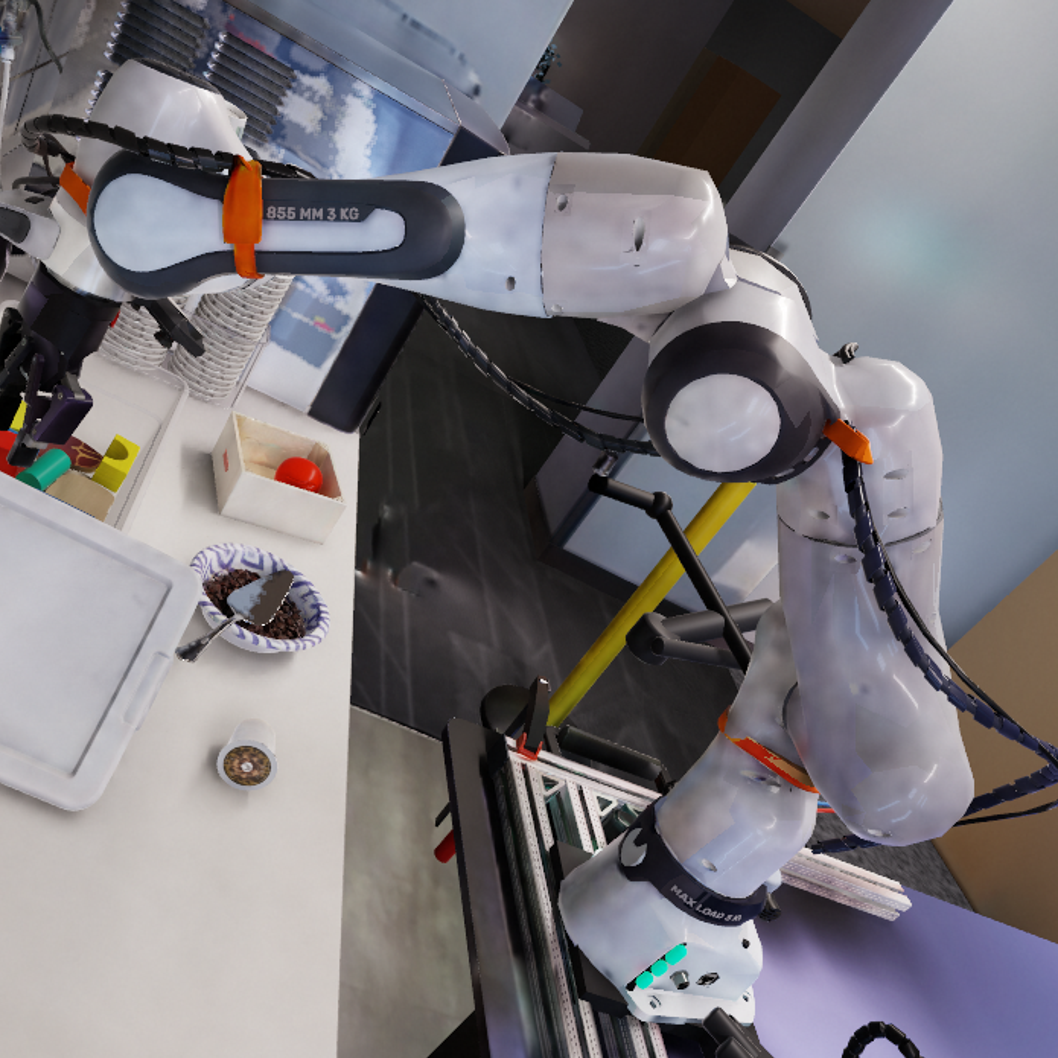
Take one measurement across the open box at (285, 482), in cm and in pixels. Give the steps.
Physical span: about 17.5 cm
Opposite edges: (213, 458), (347, 503)
Span in pixels = sqrt((347 - 213)^2 + (503 - 458)^2) = 141 px
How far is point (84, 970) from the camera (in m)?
0.629
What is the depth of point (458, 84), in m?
1.602
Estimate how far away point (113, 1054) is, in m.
0.598
